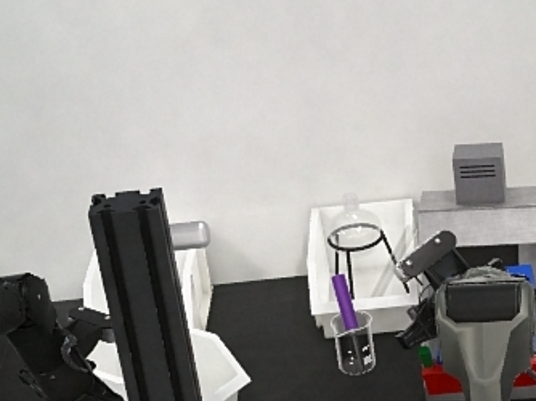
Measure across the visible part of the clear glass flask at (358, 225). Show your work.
Actual size ≈ 6.6 cm
Edges: (337, 214), (378, 236)
Size in the image = √((378 - 337)² + (236 - 214)²) = 47 px
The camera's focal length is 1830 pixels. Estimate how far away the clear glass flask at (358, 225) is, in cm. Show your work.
Depth = focal length · actual size / size in the image = 1830 · 6.6 / 47 = 257.0 cm
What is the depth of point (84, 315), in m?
2.131
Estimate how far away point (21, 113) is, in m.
2.605
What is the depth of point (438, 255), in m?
2.167
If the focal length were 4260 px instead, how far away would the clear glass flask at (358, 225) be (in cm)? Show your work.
Depth = focal length · actual size / size in the image = 4260 · 6.6 / 47 = 598.2 cm
